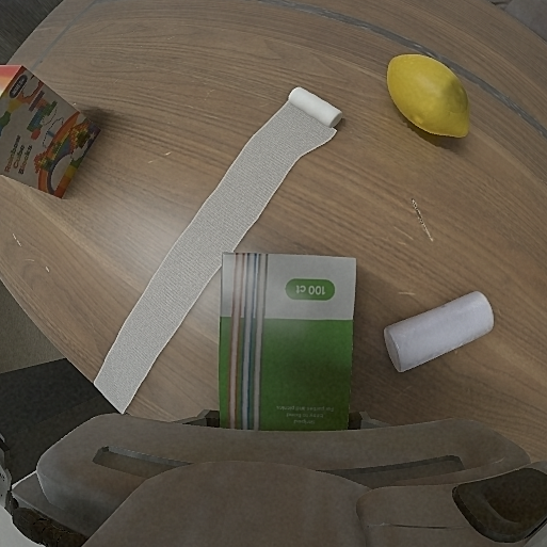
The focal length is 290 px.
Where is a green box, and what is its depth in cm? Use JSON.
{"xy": [308, 322], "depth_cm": 15.5}
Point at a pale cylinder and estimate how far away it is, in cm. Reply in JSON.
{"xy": [430, 342], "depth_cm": 18.0}
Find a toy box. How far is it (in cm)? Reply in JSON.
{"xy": [46, 137], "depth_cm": 16.2}
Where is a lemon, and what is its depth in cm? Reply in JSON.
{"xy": [425, 86], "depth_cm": 16.1}
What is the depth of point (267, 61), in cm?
21.9
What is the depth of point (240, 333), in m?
0.158
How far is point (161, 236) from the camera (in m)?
0.217
